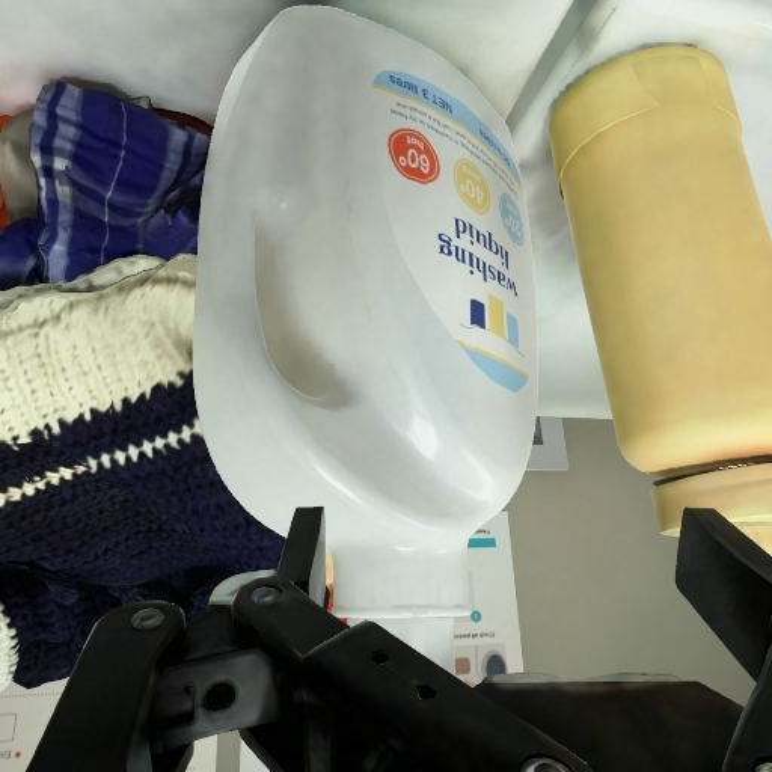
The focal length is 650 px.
| the white laundry detergent bottle @ (343, 285) forward separation from the gripper tips along the gripper's axis | 11.0 cm |
| distance from camera to the yellow bottle @ (641, 266) | 30.4 cm |
| in-plane offset from the gripper axis to the white laundry detergent bottle @ (343, 285) | left by 4.4 cm, up by 5.2 cm |
| distance, fingertips to the spot at pixel (508, 364) | 14.4 cm |
| forward reach from fingertips to the spot at pixel (640, 213) | 15.8 cm |
| range to the spot at pixel (219, 510) | 38.0 cm |
